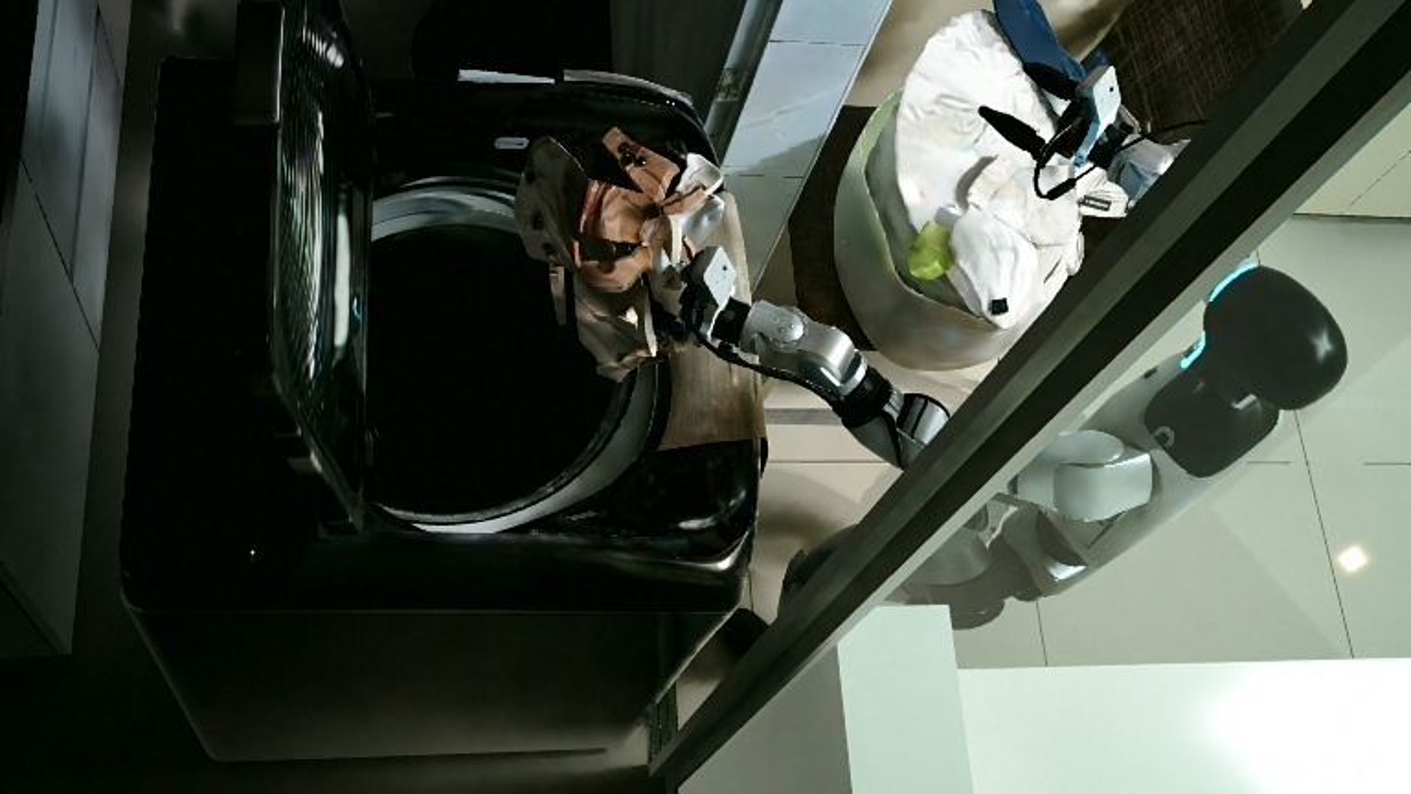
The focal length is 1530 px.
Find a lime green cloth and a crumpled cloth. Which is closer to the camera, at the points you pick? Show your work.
Lime green cloth: at (928, 249), depth ≈ 202.3 cm
Crumpled cloth: at (563, 225), depth ≈ 158.9 cm
Compare the depths: 158.9 < 202.3
Answer: crumpled cloth
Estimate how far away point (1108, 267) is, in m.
0.889
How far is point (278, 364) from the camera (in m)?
1.193
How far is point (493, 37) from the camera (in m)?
2.420
